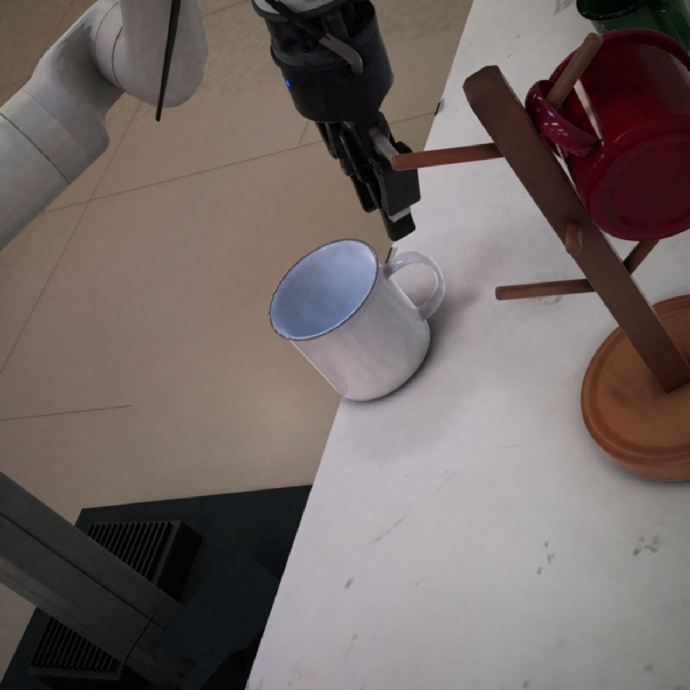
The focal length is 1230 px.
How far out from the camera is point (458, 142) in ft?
3.989

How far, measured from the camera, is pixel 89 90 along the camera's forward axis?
1145mm

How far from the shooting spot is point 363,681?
2.891 feet

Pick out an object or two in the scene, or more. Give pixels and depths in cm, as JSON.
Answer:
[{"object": "brown wooden mug stand", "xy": [623, 425], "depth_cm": 86.3}, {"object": "white mug", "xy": [366, 343], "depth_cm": 100.5}]

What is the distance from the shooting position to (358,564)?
3.121 ft

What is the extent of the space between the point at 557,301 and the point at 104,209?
6.126ft

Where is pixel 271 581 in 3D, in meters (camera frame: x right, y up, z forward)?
(-0.085, -0.272, 1.419)

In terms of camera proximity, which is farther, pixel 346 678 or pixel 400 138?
pixel 400 138

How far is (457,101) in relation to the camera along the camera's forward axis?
125.9cm

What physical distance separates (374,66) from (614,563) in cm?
37.6

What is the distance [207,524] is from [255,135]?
1.043m

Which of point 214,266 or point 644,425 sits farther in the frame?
point 214,266

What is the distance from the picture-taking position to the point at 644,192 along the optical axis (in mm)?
703

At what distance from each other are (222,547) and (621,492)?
0.955 metres

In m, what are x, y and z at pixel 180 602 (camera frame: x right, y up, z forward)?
(-0.227, -0.356, 1.703)

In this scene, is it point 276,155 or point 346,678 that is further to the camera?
point 276,155

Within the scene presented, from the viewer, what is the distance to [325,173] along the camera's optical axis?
231.8 centimetres

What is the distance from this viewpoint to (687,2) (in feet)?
3.778
